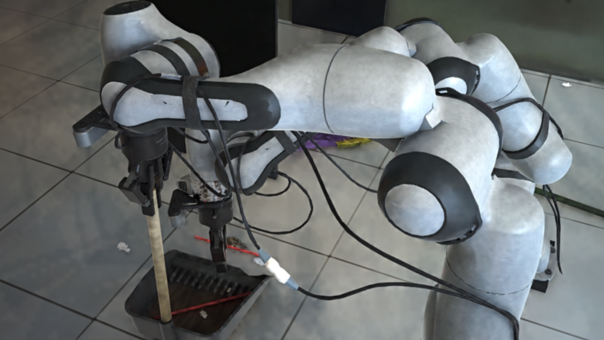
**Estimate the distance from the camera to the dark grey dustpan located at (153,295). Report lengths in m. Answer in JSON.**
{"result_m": 1.38}

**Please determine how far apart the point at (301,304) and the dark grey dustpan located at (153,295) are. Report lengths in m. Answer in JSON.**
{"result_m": 0.33}

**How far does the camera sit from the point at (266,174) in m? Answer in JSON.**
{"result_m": 1.14}

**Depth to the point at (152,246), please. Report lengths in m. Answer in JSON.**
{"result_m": 1.11}

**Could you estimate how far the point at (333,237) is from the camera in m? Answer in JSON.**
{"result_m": 1.59}

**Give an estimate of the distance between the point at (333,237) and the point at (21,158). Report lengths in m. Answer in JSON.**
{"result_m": 0.97}

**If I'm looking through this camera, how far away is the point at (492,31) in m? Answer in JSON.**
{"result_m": 2.32}

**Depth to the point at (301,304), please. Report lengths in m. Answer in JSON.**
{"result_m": 1.42}

